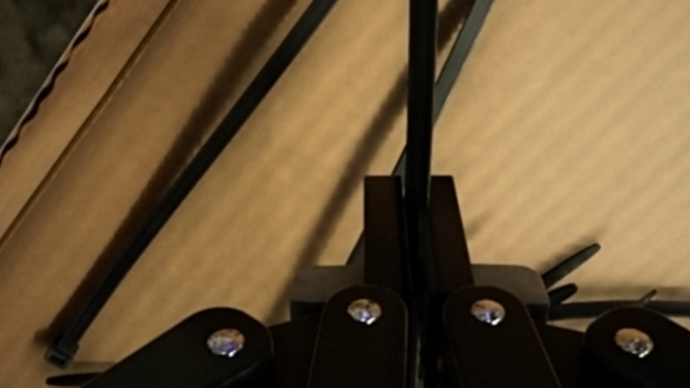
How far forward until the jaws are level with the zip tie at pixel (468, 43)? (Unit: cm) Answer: About 3.4cm.
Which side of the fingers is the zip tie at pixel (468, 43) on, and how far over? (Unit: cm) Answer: Right by 1.4cm.
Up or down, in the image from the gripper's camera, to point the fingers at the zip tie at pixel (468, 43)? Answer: Up.
